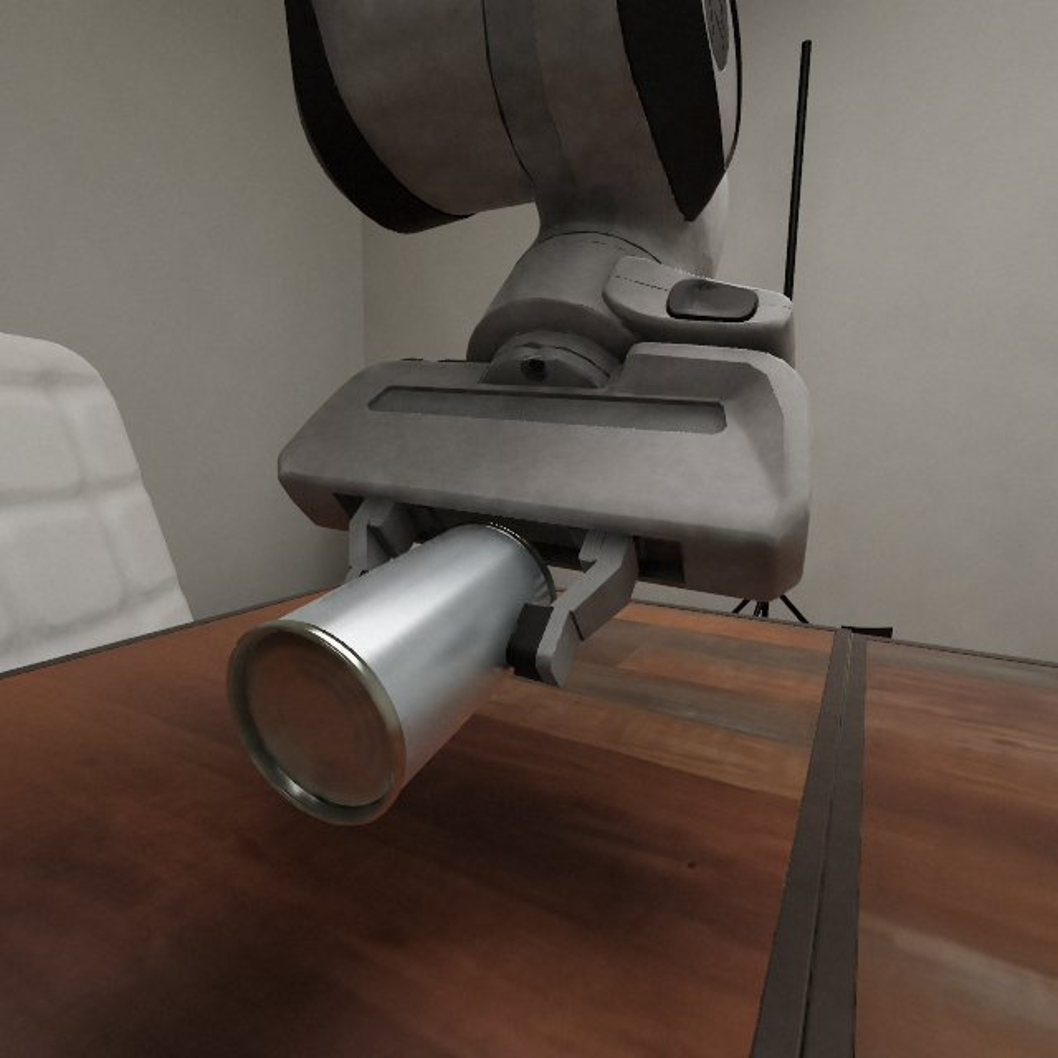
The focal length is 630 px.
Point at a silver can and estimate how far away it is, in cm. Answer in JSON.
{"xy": [357, 665], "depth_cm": 13.5}
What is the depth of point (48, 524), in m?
1.023
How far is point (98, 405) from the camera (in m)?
1.192
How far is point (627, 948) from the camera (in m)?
0.182
